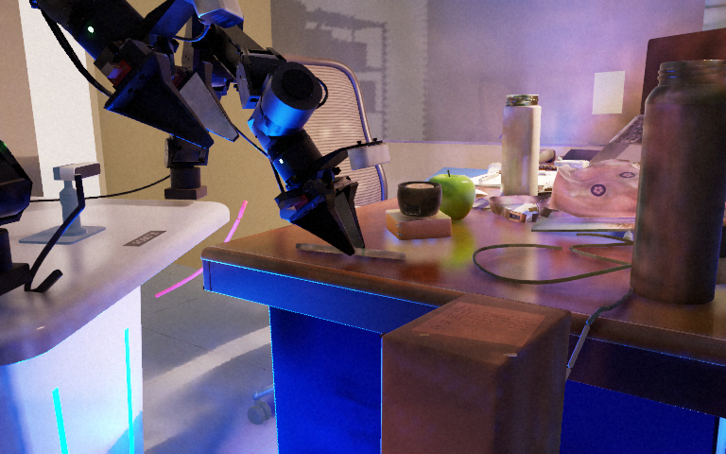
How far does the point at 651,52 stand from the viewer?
61.71 inches

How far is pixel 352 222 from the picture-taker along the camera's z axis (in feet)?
2.278

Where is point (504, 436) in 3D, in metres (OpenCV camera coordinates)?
(0.088, 0.130, 0.350)

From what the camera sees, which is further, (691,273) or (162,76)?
(691,273)

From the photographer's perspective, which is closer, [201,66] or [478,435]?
[478,435]

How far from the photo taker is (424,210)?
2.516ft

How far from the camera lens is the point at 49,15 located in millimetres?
491

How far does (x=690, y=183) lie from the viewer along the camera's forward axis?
0.482m

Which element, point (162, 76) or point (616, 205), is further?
point (616, 205)

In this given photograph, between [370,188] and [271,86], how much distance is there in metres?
1.296

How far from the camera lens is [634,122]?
1.597 m

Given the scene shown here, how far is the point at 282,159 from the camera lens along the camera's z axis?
0.670 metres

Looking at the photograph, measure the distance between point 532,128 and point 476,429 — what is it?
0.733 m

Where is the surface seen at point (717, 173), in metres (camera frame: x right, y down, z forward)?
(0.304, -0.046, 0.480)

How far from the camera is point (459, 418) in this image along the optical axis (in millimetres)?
350

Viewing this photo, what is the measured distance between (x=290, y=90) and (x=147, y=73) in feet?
0.628

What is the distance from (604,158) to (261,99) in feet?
3.927

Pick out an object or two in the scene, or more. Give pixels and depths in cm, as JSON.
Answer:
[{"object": "brown thermos bottle", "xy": [674, 262], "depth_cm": 49.9}, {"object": "pink tissue pack", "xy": [603, 197], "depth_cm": 80.5}, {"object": "cable", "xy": [620, 268], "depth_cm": 55.6}, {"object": "black bottle cap", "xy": [415, 199], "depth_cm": 76.1}]
